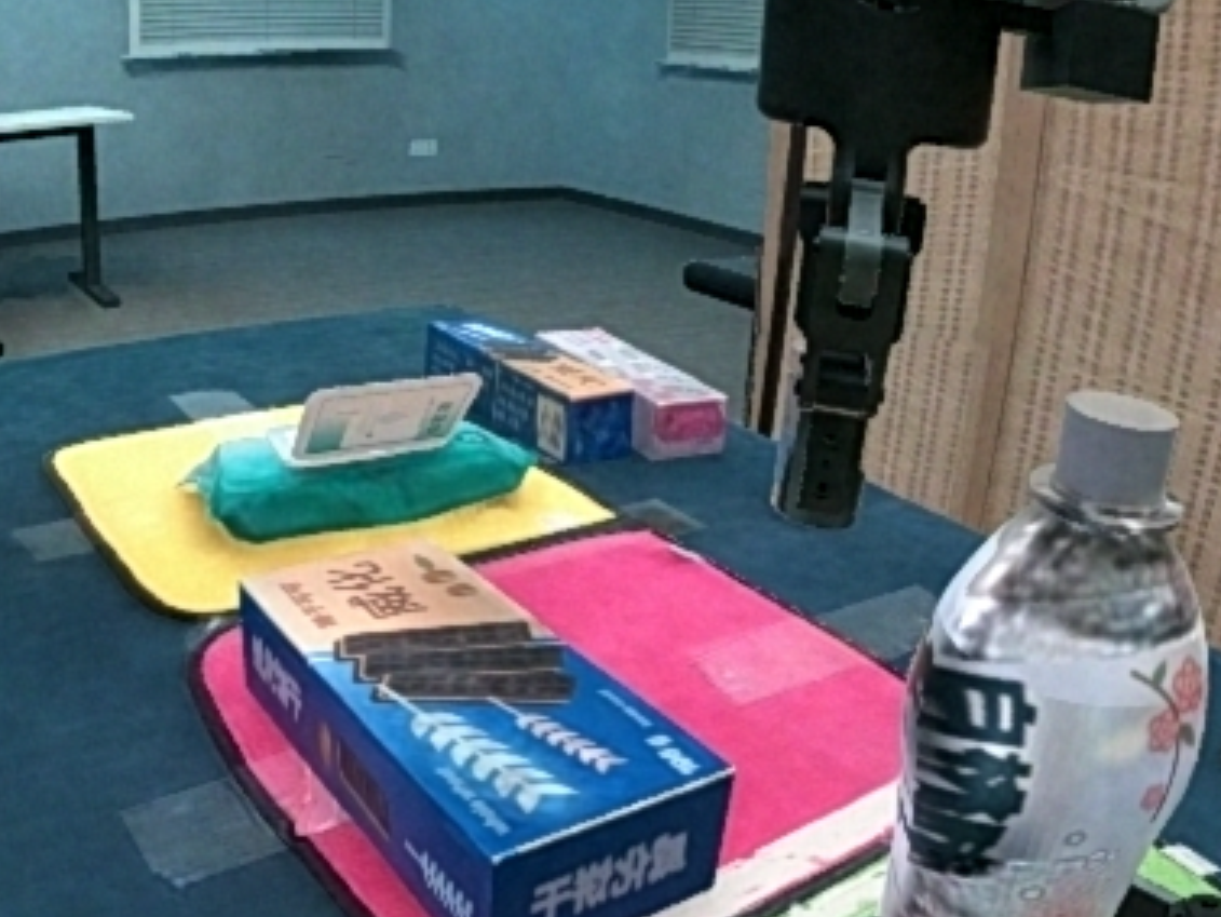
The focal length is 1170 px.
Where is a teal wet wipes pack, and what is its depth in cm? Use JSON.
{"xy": [387, 426], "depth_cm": 64.9}
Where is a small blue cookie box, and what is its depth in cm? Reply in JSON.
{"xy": [571, 429], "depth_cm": 76.0}
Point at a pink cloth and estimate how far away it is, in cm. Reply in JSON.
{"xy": [782, 720], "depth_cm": 49.6}
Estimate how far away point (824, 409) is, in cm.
34.4
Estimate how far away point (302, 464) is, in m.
0.655
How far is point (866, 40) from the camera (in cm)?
29.7
